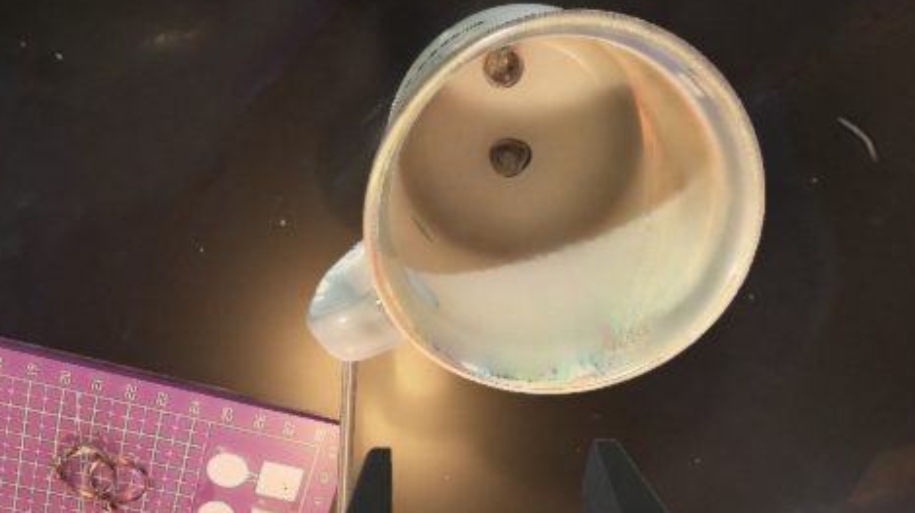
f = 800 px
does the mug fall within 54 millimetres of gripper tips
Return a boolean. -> false
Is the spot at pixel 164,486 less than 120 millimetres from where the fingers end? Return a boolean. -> false
